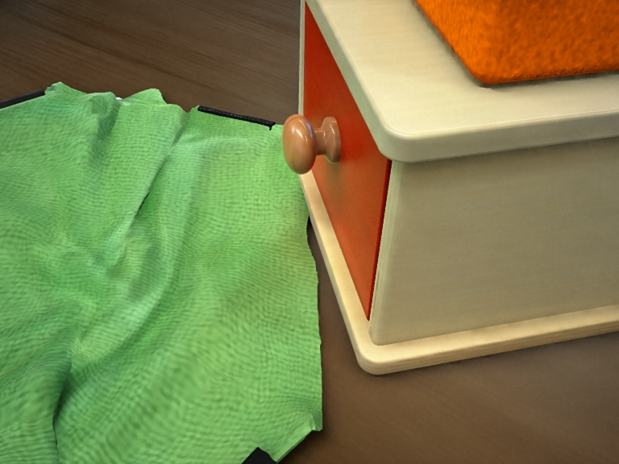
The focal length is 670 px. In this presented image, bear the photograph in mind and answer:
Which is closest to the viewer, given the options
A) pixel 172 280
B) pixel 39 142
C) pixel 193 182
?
pixel 172 280

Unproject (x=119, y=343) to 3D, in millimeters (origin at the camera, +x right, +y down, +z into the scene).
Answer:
(-72, 42, 253)

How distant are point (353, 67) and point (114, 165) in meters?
0.172

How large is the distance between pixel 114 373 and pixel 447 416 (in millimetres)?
122

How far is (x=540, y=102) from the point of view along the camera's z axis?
18.5cm

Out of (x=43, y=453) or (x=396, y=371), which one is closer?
(x=43, y=453)

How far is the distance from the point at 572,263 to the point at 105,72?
0.286 m

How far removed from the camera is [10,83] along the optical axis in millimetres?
385

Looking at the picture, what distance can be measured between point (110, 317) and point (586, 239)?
177 millimetres

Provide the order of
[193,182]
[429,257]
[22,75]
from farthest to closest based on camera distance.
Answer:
[22,75]
[193,182]
[429,257]

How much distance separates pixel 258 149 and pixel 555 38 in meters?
0.186

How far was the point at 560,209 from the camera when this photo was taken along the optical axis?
8.56 inches

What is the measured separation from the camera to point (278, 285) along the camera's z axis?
0.277m

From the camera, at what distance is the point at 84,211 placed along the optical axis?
306mm

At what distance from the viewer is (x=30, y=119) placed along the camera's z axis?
34.7 cm

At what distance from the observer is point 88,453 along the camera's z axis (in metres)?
0.221

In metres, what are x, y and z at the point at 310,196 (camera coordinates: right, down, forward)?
(0.001, -0.016, 0.307)

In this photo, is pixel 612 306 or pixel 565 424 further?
pixel 612 306

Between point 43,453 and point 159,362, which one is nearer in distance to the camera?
point 43,453

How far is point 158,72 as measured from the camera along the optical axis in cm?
39.8

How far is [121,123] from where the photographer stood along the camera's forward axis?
353 millimetres

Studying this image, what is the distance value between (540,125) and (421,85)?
0.112 ft

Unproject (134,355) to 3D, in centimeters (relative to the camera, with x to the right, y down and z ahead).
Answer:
(-6.6, 4.6, 25.2)
